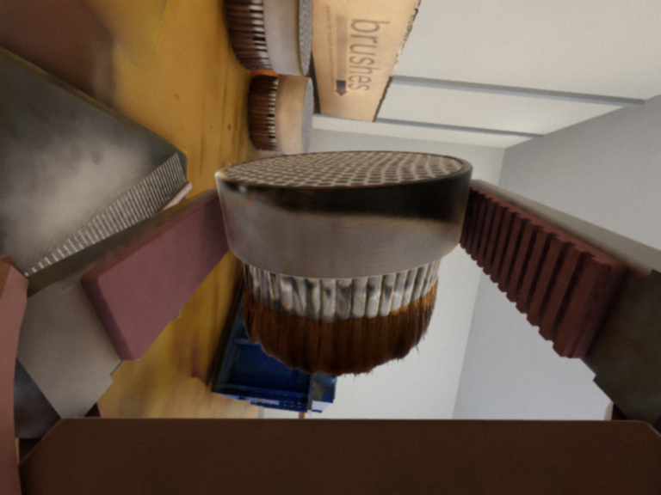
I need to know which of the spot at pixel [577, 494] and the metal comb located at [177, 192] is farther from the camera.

the metal comb located at [177, 192]

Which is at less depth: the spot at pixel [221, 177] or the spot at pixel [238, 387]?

the spot at pixel [221, 177]

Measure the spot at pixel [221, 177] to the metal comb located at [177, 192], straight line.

approximately 97 millimeters

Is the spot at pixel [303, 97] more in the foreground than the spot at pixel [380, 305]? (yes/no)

no

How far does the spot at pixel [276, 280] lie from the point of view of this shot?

approximately 83 millimeters

